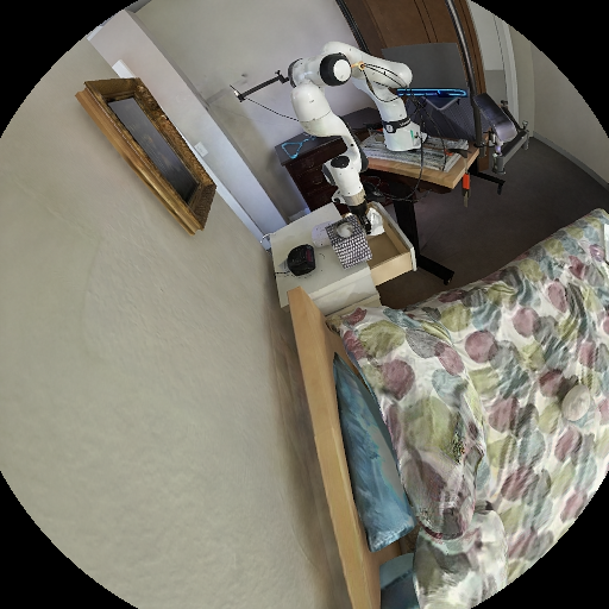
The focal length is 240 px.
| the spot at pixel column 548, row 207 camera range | 112.3 cm. |
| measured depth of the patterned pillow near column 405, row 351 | 62.4 cm. |
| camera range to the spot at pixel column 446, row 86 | 62.0 cm. |
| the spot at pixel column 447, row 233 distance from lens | 147.9 cm. |
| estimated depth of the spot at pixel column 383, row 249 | 103.7 cm. |
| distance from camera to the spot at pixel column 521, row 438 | 48.0 cm. |
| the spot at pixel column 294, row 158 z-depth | 135.0 cm. |
